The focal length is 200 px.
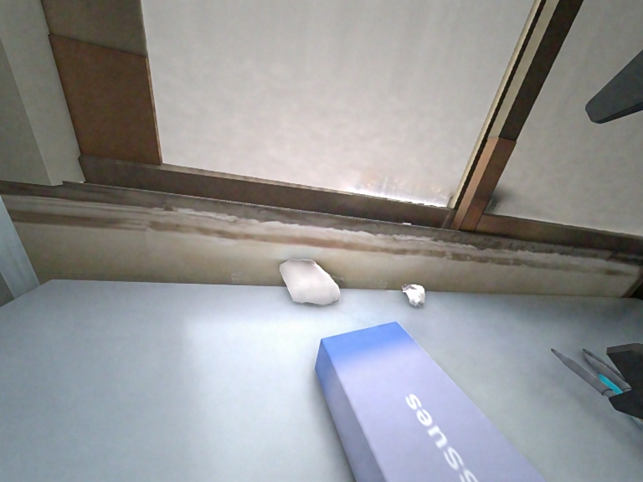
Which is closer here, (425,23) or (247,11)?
(247,11)

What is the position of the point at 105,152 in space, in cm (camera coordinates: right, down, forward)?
(-35.6, -14.5, 32.5)

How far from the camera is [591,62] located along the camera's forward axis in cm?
37.3

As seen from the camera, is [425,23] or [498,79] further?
[498,79]

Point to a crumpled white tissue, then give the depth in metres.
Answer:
(419,293), 0.374 metres

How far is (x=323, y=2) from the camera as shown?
0.302m

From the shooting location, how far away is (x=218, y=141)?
0.350 metres

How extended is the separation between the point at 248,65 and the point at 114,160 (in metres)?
0.271

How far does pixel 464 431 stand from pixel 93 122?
23.36 inches

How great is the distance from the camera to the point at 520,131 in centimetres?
39.3

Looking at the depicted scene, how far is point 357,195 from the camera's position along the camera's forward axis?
1.381 feet

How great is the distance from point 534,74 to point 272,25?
0.462 metres

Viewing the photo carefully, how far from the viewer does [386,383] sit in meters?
0.179

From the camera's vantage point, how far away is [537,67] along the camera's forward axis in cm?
35.1

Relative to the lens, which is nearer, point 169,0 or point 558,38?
point 169,0

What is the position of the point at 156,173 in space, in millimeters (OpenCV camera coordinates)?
(-286, -117, 343)

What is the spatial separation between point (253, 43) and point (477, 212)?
0.540 metres

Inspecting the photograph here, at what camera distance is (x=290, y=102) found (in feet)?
1.132
